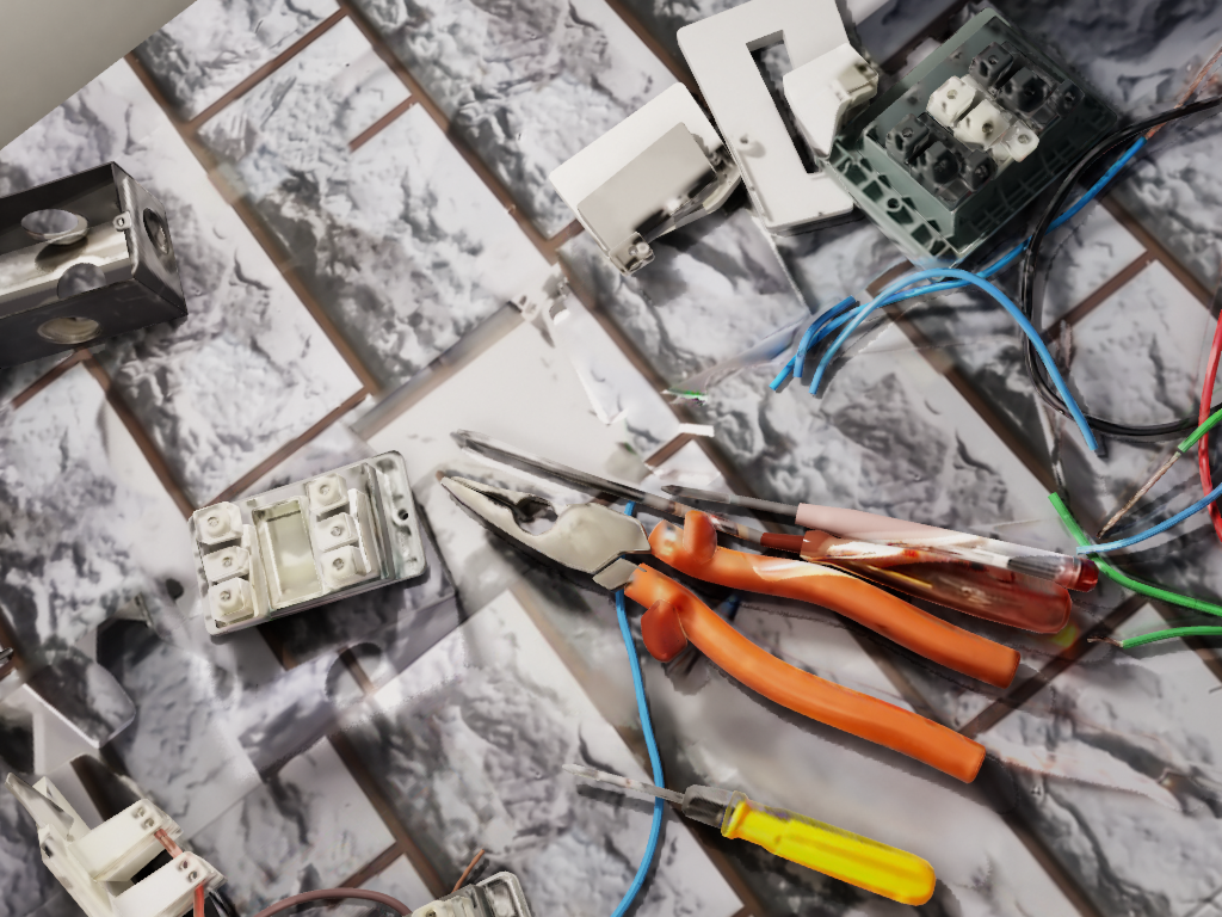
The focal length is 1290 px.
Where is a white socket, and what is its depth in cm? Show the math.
Position in the image: (303, 530)
Opposite edges: (196, 576), (415, 510)
Apparent size = √((415 − 196)² + (576 − 510)²) = 229 px
Physical size ≈ 9.4 cm
Distance from the camera = focal length × physical size / apparent size = 1290 × 9.4 / 229 = 53.0 cm
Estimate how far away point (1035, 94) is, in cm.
48.3
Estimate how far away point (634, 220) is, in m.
0.51
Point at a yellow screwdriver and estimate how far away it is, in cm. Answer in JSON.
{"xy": [859, 862], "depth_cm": 44.6}
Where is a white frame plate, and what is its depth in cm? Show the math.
Position in the image: (785, 196)
Opposite edges: (724, 140), (874, 69)
Apparent size = √((874 − 724)² + (140 − 69)²) = 166 px
Physical size ≈ 6.5 cm
Distance from the camera = focal length × physical size / apparent size = 1290 × 6.5 / 166 = 50.5 cm
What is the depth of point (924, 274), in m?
0.50
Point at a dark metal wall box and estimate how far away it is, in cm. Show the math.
Position in the image: (48, 327)
Opposite edges: (51, 181), (98, 341)
Apparent size = √((98 − 51)² + (341 − 181)²) = 167 px
Physical size ≈ 6.8 cm
Distance from the camera = focal length × physical size / apparent size = 1290 × 6.8 / 167 = 52.5 cm
